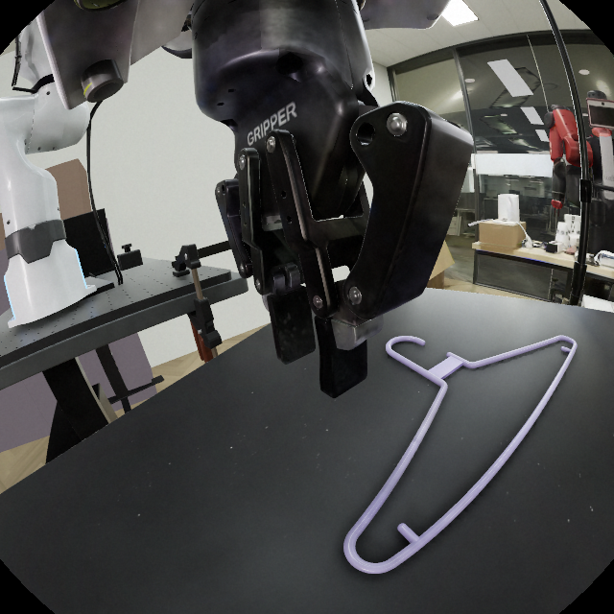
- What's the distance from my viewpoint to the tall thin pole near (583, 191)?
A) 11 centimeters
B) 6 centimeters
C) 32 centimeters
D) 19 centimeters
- C) 32 centimeters
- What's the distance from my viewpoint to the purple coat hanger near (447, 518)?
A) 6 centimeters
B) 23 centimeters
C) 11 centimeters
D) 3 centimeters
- C) 11 centimeters
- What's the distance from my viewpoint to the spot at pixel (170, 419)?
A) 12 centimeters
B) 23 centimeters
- B) 23 centimeters
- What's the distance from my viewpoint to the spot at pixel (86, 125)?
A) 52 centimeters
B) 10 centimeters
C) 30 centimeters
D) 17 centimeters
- C) 30 centimeters
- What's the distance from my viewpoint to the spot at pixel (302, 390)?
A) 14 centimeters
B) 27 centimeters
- B) 27 centimeters
